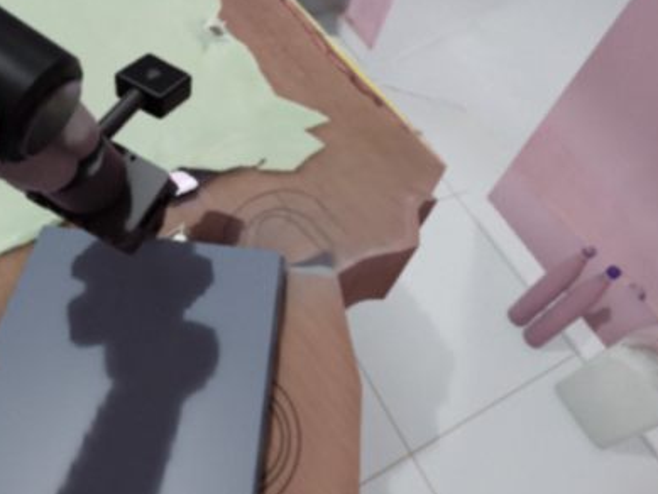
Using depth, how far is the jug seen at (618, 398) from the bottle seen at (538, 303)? Close to 28.7 cm.
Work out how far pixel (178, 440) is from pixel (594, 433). approx 120.7 cm
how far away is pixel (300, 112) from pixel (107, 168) It comes to 40.0 cm.
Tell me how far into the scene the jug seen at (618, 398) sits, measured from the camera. Roughly 120.1 cm.
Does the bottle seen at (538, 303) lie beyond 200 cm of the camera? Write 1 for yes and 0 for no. 0
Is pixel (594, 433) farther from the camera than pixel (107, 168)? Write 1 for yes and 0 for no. 1
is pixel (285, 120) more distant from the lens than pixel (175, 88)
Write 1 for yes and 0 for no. 1
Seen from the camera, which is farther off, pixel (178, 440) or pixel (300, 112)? Probably pixel (300, 112).
